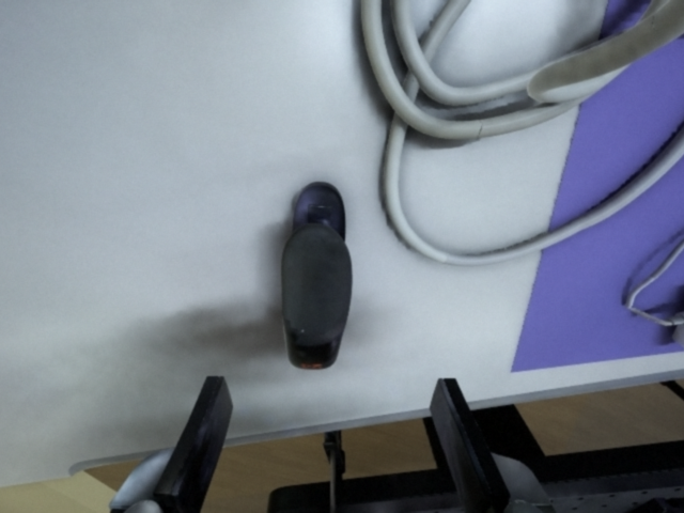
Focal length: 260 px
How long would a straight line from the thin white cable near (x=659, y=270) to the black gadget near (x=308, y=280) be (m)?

0.254

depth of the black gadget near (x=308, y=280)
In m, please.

0.130

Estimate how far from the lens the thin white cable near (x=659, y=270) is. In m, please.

0.200

